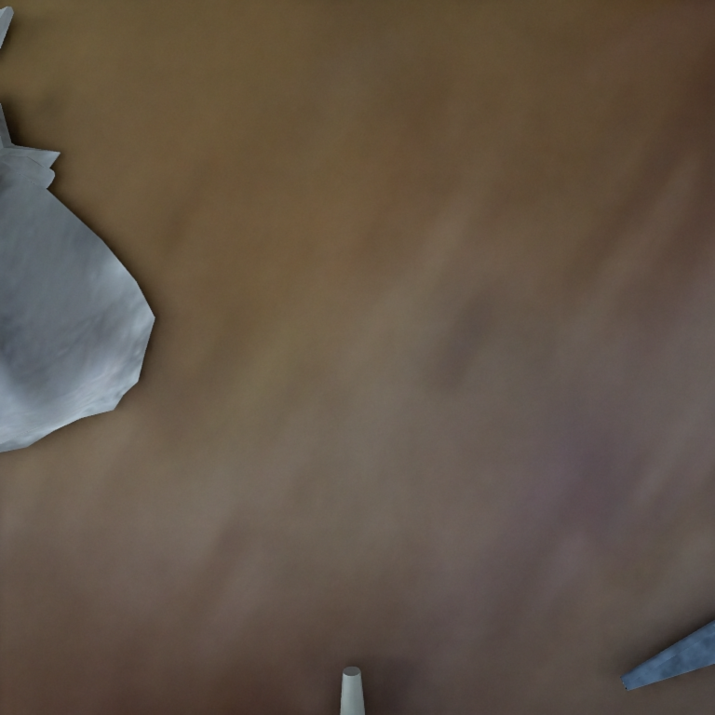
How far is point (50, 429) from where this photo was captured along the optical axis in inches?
3.38

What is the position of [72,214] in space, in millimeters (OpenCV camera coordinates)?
(-29, -15, 82)

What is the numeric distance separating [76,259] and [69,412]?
0.053ft

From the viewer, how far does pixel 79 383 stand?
0.272ft

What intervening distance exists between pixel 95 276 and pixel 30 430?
0.059ft

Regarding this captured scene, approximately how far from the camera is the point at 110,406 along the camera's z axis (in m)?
0.086

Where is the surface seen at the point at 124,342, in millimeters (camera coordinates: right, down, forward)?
(-24, -2, 84)

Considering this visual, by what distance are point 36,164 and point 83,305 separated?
15mm

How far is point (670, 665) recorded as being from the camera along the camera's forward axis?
92mm

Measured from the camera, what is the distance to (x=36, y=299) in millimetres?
81

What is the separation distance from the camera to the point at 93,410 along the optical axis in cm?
8.6

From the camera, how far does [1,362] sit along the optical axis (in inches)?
3.18

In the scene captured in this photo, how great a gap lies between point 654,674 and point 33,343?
0.077m

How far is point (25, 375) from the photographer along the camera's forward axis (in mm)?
81
